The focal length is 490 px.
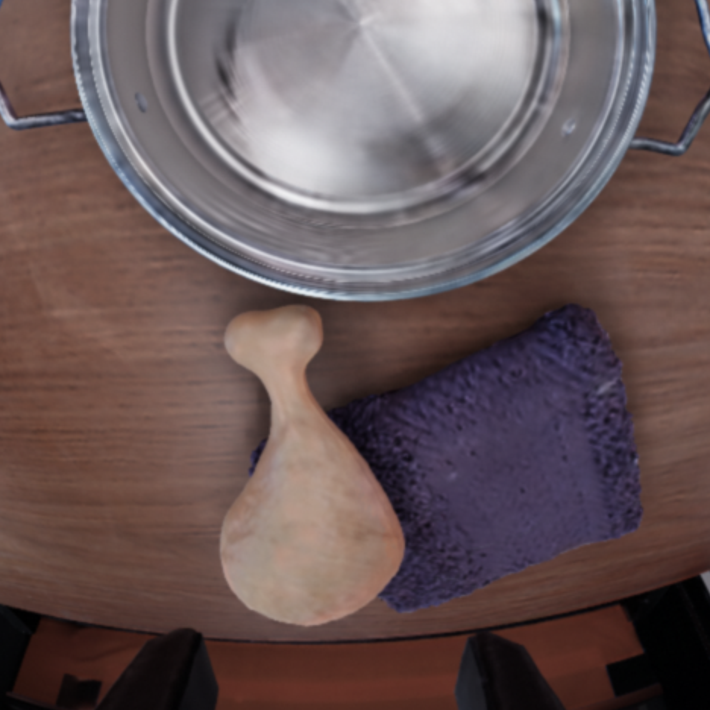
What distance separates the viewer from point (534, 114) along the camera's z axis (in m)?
0.09

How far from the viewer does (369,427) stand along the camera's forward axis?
4.85 inches

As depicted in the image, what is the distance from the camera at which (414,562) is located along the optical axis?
153 mm

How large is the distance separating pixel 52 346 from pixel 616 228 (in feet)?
0.53

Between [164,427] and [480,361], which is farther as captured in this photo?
[164,427]

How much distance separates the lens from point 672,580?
22.3 cm

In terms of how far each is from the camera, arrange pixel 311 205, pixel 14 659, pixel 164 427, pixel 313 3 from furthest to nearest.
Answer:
pixel 14 659, pixel 164 427, pixel 311 205, pixel 313 3

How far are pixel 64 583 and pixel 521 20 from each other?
0.29 m

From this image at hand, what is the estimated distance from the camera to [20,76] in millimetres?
85

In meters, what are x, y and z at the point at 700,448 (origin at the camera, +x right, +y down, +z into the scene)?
(0.138, 0.040, 0.161)

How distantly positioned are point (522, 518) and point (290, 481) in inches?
3.18

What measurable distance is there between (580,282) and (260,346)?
0.08 metres

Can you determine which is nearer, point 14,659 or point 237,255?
point 237,255

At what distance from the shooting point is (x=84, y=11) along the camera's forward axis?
0.06 m

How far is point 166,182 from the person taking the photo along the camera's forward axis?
0.08 m

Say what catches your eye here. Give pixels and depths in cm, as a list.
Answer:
- purple cloth (560, 452): 13.1 cm

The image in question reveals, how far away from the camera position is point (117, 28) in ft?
0.22

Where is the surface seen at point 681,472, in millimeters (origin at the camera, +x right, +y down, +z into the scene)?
(135, 51, 168)
